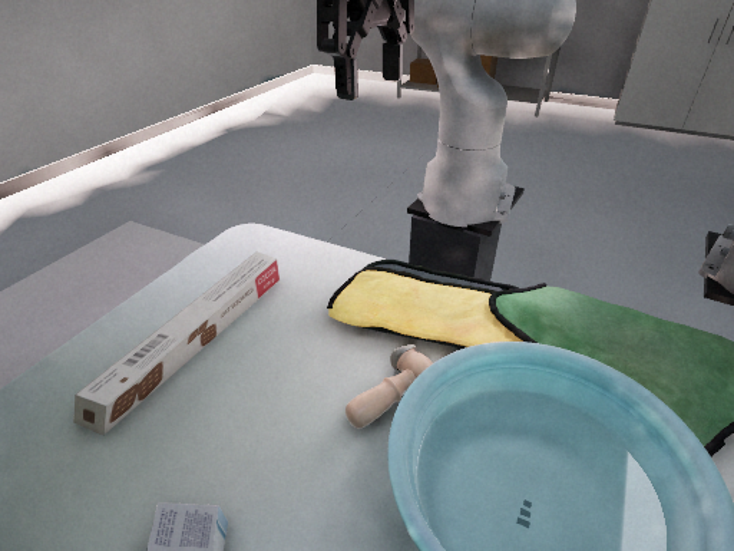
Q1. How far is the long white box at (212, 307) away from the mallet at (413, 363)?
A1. about 26.8 centimetres

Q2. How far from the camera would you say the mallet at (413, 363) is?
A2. about 52.6 centimetres

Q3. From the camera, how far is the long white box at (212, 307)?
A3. about 58.7 centimetres

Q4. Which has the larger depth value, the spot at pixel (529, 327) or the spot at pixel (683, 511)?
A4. the spot at pixel (529, 327)

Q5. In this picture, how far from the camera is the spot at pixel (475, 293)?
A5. about 64.7 centimetres

